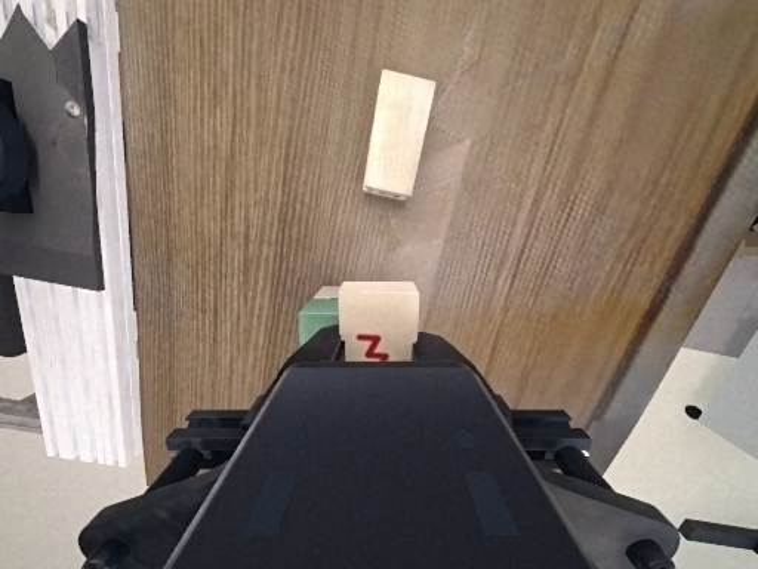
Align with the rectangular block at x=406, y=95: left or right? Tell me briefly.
Right for the rectangular block at x=406, y=95.
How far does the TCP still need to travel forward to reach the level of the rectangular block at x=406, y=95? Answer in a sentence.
It's 64mm.
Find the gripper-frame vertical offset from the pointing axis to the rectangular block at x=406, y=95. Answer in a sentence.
The gripper should go 122mm up.
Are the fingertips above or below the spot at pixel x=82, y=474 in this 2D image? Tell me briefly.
The fingertips appear above the spot at pixel x=82, y=474 in the 2D image.
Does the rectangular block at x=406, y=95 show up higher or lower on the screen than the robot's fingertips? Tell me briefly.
The rectangular block at x=406, y=95 is higher in the picture.
